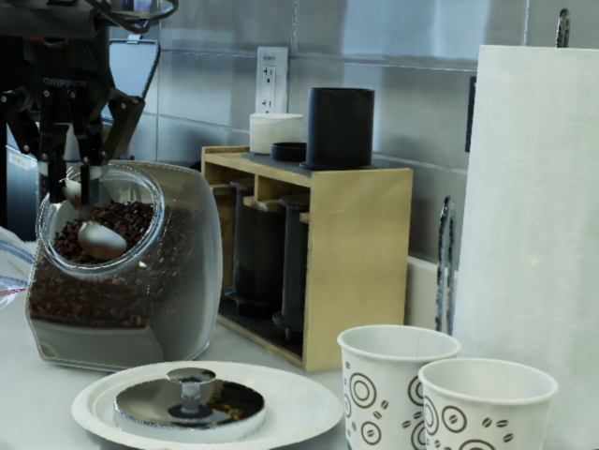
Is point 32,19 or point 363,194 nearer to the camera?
point 32,19

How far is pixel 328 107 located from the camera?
40.30 inches

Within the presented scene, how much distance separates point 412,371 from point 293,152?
0.453 m

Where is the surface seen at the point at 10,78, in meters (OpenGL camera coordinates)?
(-0.436, 0.221, -1.544)

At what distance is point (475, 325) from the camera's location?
745 mm

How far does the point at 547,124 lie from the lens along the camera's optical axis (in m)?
0.692

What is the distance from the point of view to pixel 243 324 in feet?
3.751

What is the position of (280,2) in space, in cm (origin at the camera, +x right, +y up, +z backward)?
(-2.4, 28.3, -130.4)

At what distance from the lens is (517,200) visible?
2.329ft

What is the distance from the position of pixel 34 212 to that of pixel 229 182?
0.895 feet

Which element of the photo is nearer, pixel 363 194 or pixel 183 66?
pixel 363 194

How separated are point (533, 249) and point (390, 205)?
1.103 feet

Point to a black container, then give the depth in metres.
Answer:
(337, 109), 1.022 metres

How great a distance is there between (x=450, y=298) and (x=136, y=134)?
100.3 centimetres

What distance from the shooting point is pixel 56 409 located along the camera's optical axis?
88.9 centimetres

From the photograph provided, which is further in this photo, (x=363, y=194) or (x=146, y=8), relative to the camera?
(x=146, y=8)

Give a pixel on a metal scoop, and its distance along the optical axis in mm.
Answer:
(97, 241), 971 mm

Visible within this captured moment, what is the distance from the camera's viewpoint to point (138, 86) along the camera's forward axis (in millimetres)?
1336

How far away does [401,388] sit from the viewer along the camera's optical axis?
696mm

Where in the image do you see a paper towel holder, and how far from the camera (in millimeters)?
[449, 205], 779 millimeters
